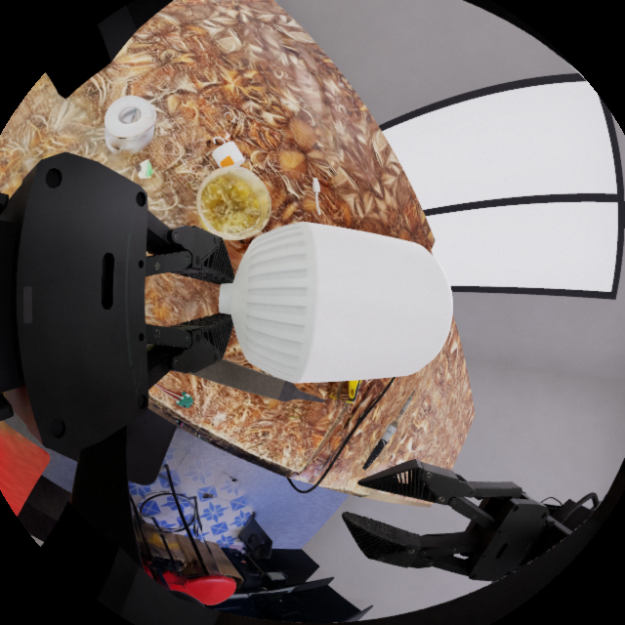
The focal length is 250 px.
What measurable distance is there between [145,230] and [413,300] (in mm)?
152

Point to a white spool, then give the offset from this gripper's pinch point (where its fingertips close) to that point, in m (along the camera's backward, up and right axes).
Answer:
(124, 128), offset (0.078, 0.143, -0.087)

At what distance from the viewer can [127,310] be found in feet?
0.21

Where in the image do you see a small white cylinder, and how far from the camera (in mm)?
[229,150], 194 mm

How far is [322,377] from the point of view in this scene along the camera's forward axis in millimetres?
165

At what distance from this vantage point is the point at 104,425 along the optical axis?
4.8 centimetres

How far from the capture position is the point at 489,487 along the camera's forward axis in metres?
0.12

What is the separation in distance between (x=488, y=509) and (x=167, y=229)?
12.47 inches

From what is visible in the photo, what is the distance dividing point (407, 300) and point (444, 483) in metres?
0.14

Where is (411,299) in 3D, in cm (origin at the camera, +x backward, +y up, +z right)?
(-15.4, 0.9, 6.5)

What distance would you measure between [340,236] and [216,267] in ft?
0.27

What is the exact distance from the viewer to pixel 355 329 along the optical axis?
145mm

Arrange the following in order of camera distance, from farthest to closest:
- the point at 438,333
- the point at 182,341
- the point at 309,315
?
the point at 438,333 → the point at 309,315 → the point at 182,341

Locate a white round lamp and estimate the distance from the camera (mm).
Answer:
(309, 328), 137 mm

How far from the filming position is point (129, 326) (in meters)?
0.06

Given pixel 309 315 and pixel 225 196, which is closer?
pixel 309 315

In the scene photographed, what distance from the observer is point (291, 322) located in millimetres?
137

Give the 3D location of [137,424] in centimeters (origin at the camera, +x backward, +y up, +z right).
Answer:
(-73.8, -44.2, -69.3)

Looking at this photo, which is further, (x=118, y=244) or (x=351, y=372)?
(x=351, y=372)

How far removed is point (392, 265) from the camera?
155mm
